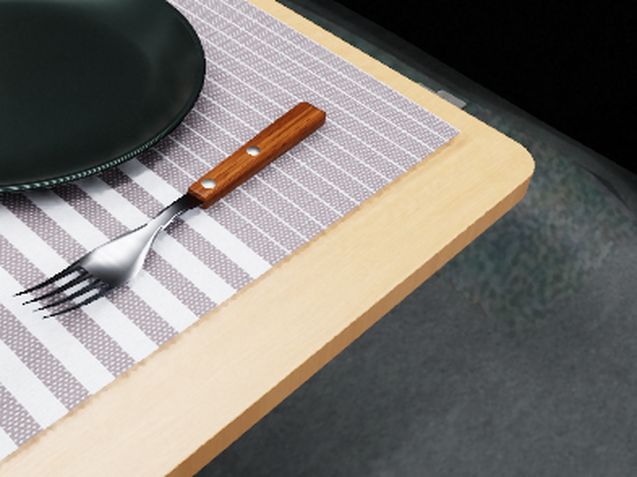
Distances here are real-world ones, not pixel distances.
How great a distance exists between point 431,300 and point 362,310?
0.894 metres

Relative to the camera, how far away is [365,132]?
0.493 meters

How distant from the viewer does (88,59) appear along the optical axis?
1.649 ft

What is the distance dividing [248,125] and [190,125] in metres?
0.032

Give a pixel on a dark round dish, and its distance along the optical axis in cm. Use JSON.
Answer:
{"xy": [41, 42], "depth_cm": 50.9}

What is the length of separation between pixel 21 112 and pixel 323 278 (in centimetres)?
18.3

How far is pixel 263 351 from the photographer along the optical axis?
38.3cm

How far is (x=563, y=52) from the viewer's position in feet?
4.278

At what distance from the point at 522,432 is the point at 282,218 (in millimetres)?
800

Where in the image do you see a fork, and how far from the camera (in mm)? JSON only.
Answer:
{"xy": [263, 150], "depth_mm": 459}

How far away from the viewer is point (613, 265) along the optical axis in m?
1.378

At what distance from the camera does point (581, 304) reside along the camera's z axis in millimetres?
1312

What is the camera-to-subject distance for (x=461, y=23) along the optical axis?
1414 millimetres

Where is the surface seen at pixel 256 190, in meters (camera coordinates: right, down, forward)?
(-0.031, -0.024, 0.450)

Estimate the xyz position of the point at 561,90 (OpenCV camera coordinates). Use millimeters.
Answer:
(369, -225, 1339)

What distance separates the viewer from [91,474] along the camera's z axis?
1.097 ft
